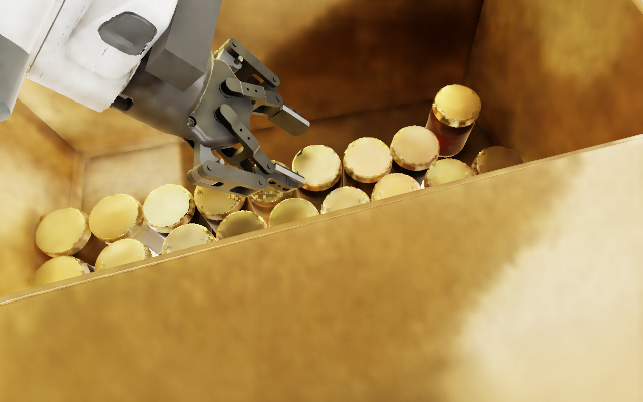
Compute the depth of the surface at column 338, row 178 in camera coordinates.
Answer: ~41.9 cm
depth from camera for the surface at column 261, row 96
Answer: ~35.5 cm
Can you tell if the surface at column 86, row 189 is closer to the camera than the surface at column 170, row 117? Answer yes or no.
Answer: No
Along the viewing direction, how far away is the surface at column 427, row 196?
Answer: ~21.3 cm
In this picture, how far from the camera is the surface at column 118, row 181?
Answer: ~50.7 cm
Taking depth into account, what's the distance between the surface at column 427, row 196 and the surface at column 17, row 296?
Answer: ~20.9 cm
